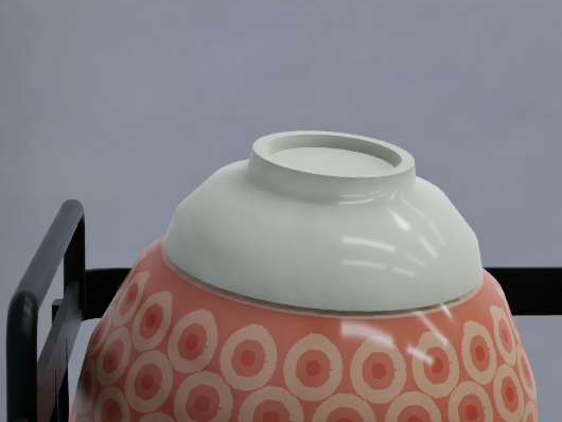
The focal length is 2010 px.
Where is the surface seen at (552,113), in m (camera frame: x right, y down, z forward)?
(0.128, -0.046, 0.943)

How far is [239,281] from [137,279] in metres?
0.033

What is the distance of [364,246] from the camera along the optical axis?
44.6cm

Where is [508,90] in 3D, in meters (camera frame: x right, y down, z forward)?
(0.107, -0.056, 0.940)

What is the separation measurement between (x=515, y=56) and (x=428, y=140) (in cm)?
5.7

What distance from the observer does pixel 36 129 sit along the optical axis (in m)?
0.917

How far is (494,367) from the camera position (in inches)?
18.03

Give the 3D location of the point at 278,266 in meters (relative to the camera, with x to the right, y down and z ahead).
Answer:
(-0.001, 0.012, 0.443)

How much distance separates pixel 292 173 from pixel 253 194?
0.010 metres

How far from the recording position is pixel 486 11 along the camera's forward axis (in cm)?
93.3

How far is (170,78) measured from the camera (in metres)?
0.921

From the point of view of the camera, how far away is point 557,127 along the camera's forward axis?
94.4 cm

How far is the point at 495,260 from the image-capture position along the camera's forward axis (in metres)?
0.949

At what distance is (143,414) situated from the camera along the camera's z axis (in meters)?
0.449

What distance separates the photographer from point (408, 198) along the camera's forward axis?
0.463 m

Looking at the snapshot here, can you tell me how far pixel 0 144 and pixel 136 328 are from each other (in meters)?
0.470

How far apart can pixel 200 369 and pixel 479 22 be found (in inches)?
20.38

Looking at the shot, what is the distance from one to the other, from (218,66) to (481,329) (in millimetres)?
481

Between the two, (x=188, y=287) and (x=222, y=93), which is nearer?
(x=188, y=287)
